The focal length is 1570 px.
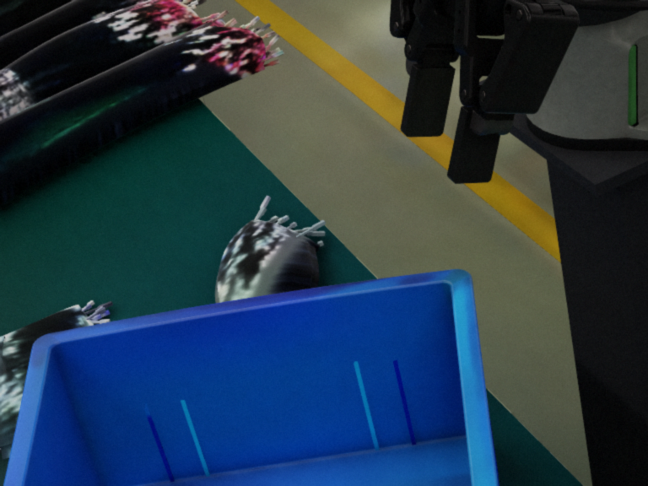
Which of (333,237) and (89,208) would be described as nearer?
(333,237)

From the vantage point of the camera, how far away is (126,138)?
1.807 m

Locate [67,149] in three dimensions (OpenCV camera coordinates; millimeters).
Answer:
(-286, -104, 1751)

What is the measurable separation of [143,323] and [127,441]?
0.119 m

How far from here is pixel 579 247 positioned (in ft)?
5.098

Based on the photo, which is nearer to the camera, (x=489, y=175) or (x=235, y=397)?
(x=489, y=175)

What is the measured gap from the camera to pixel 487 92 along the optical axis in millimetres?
721

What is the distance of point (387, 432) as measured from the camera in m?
1.262

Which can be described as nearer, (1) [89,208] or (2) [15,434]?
(2) [15,434]

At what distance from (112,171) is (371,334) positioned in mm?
631

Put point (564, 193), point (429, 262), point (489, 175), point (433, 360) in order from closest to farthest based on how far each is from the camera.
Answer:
point (489, 175), point (433, 360), point (564, 193), point (429, 262)

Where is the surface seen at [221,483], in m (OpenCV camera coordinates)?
(-0.083, 0.196, 1.277)

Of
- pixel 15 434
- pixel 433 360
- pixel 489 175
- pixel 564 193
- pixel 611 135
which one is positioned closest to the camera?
pixel 489 175

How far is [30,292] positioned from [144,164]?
0.776 ft

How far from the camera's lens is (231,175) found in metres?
1.693

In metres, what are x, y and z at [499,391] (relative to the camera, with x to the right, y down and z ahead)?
(0.271, 0.229, 2.419)

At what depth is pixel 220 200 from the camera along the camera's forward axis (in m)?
1.654

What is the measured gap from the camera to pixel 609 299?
1538 millimetres

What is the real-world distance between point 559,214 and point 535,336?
0.970 meters

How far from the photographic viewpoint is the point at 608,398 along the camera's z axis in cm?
164.0

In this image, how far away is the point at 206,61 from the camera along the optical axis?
1828 millimetres

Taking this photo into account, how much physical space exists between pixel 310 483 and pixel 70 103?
678 millimetres

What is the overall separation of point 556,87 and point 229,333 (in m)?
0.385
